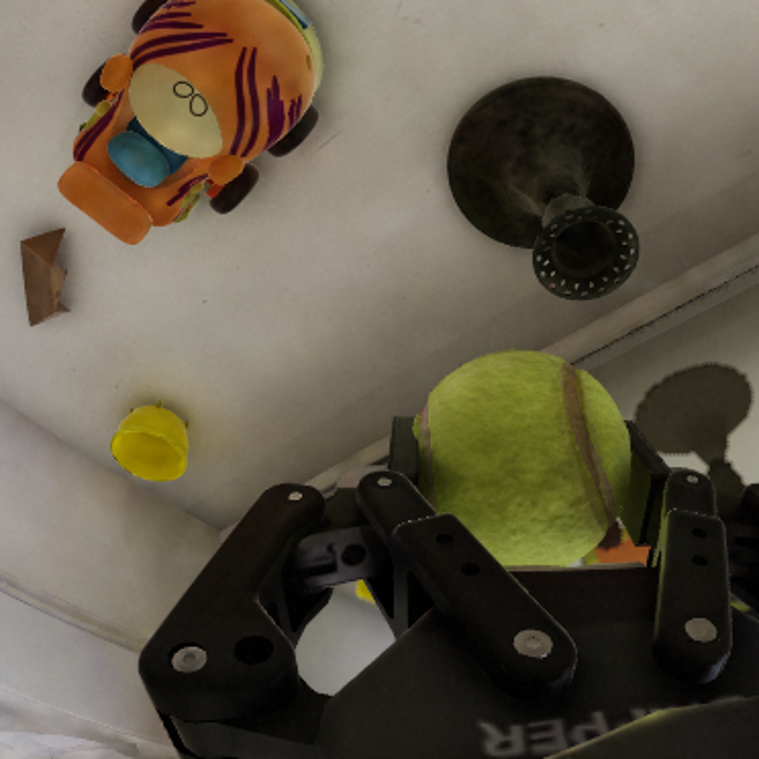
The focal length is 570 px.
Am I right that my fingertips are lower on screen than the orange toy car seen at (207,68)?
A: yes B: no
A
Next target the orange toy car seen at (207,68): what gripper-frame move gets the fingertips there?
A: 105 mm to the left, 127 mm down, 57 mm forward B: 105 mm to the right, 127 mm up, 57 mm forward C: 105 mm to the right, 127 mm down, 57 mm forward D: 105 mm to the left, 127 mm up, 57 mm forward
D
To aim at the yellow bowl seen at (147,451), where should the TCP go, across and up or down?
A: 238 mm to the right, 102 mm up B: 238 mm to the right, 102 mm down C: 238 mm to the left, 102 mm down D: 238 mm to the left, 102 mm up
C
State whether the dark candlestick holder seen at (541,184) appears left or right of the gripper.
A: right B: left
A
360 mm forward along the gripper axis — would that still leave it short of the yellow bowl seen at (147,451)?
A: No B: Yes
A
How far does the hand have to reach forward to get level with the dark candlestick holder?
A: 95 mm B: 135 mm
A
